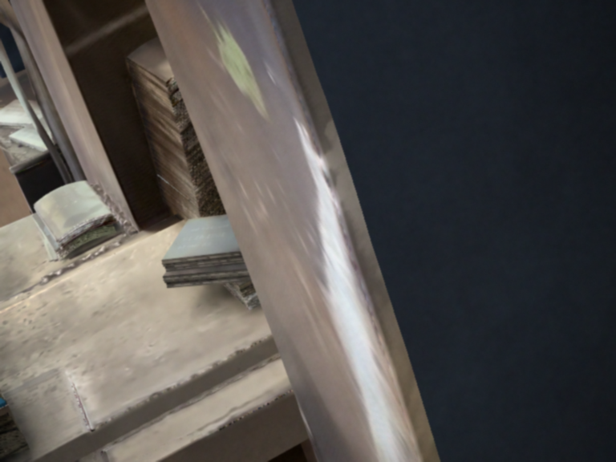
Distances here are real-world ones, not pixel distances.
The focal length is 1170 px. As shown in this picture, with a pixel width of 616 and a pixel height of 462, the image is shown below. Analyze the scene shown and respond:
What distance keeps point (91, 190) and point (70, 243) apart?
8.9 cm

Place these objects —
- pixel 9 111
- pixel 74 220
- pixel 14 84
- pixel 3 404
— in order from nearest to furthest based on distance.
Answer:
pixel 3 404
pixel 74 220
pixel 14 84
pixel 9 111

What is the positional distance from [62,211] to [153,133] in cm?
16.0

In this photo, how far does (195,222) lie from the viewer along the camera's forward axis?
1022 millimetres

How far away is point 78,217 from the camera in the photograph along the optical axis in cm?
120.7

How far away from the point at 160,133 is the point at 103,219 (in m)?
0.137

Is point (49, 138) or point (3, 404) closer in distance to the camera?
point (3, 404)

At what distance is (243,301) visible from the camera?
0.973 metres

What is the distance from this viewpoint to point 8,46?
186.4cm

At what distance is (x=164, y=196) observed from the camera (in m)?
1.185

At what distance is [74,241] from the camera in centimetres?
120.3

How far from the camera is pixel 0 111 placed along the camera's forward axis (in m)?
1.720

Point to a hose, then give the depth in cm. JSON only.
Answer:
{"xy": [58, 159], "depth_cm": 148.7}

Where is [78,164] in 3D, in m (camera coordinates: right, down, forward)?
(-0.296, -0.086, 1.506)

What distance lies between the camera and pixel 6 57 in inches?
57.35

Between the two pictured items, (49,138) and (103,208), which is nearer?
(103,208)

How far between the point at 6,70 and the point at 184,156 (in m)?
0.487

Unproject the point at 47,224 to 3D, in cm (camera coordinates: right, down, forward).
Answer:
(-27.4, -0.7, 122.9)
